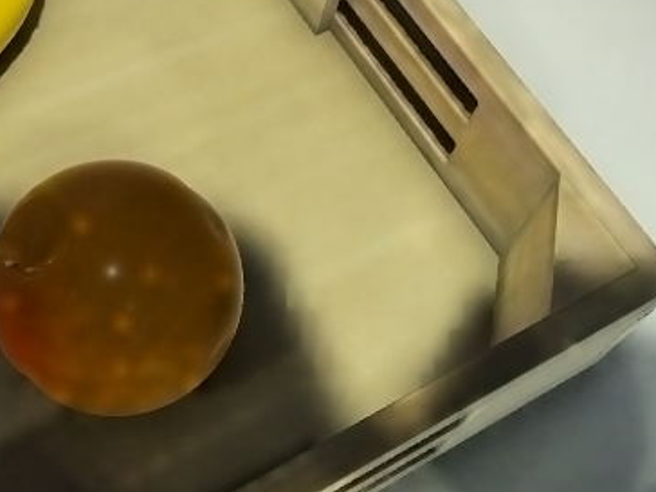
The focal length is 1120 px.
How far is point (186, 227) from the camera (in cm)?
24.8
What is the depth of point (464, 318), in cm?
30.7
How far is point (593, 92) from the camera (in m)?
0.360
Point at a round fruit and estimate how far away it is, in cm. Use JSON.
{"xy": [105, 262], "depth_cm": 23.8}
